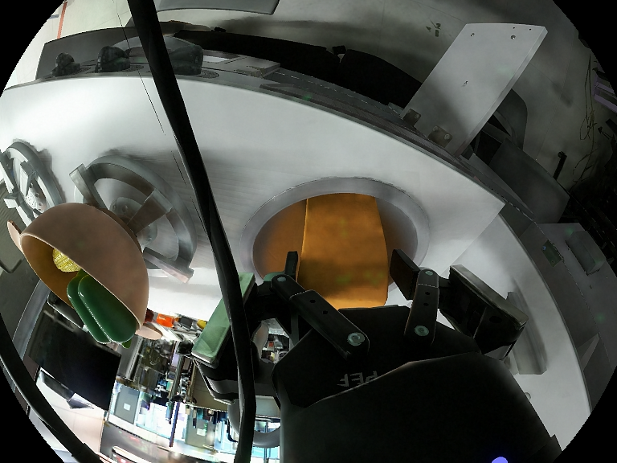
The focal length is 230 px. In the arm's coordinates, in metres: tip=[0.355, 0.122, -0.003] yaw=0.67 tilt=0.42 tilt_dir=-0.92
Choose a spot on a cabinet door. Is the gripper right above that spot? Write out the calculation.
Cabinet door: pixel (475, 51)
Going straight down, the gripper lands at: (336, 205)
Offset right in the picture ≈ 0.216 m
Offset up in the picture ≈ 0.186 m
Picture right, in the arm's axes = (cos(yaw), sin(yaw)) = (cos(0.67), sin(0.67)) = (0.784, 0.621)
Picture up, in the arm's axes = (-sin(yaw), cos(yaw)) = (-0.621, 0.784)
Move = offset right × picture right + offset up × picture up = 0.216 × (0.784, 0.621) + 0.186 × (-0.621, 0.784) = (0.054, 0.280) m
Goal = tip + move = (0.355, 0.122) + (0.054, 0.280) = (0.409, 0.402) m
Distance to move = √(0.054² + 0.280²) = 0.285 m
Lined up (within 0.02 m)? 0.285 ≥ 0.02, so no
